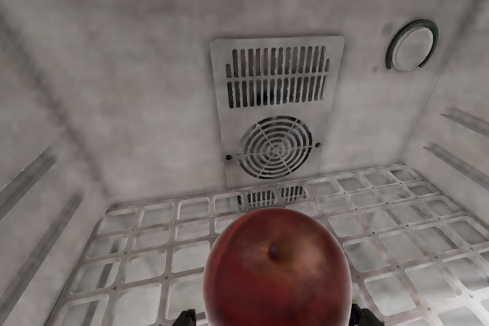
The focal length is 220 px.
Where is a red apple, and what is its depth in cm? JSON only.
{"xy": [262, 310], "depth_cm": 8.9}
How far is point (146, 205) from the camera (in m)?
0.225
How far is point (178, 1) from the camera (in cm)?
14.2
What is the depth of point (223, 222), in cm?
28.6
